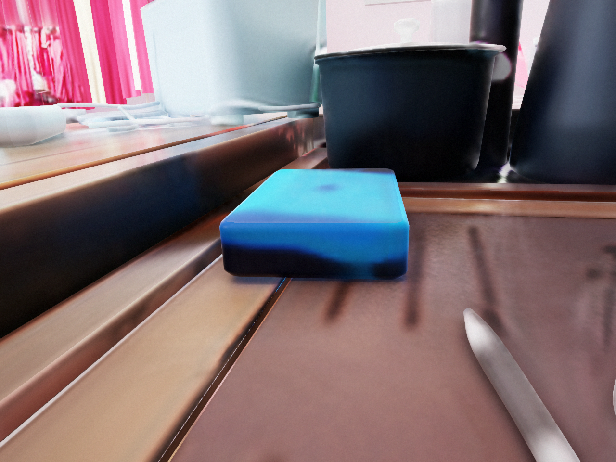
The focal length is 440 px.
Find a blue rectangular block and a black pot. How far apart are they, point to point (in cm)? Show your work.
Blue rectangular block: at (318, 212), depth ≈ 18.3 cm
Black pot: at (435, 135), depth ≈ 35.9 cm
Gap in the image plane ≈ 12.1 cm
Depth gap = 35.9 − 18.3 = 17.6 cm
Distance = √(gap in the image plane² + depth gap²) = √(12.1² + 17.6²) = 21.4 cm
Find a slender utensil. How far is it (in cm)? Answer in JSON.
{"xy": [499, 370], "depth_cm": 10.5}
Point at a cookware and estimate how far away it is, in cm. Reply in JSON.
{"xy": [400, 28], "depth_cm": 39.2}
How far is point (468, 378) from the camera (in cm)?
11.5
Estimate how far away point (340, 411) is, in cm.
10.5
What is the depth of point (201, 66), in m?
0.392
